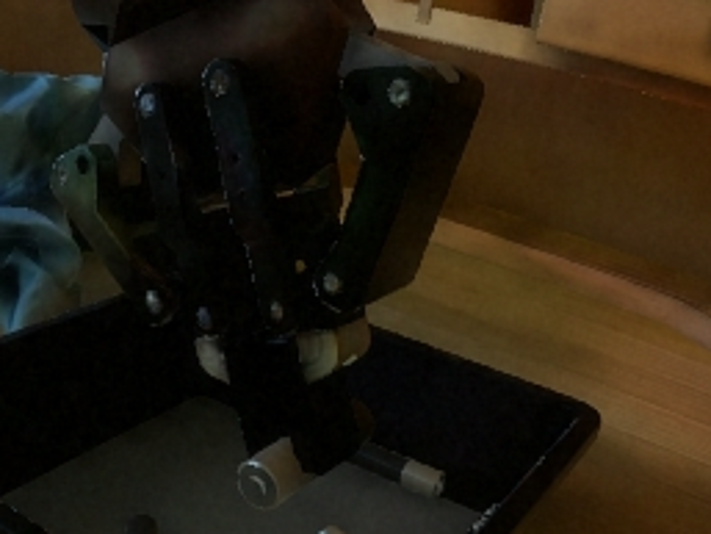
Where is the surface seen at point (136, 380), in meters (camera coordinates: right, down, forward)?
(-0.083, 0.041, 0.333)

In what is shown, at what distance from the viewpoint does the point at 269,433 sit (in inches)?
9.49

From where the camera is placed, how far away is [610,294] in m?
0.564

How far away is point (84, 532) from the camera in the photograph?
0.265 m

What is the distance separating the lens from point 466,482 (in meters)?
0.313

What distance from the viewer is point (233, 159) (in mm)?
214

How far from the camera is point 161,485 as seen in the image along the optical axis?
296 mm

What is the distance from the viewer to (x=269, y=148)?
0.711 ft

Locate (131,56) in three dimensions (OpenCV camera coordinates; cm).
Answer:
(-6.0, -5.7, 23.4)

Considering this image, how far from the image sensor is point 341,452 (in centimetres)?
23.8

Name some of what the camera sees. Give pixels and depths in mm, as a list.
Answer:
- large battery (261, 477): 224 mm
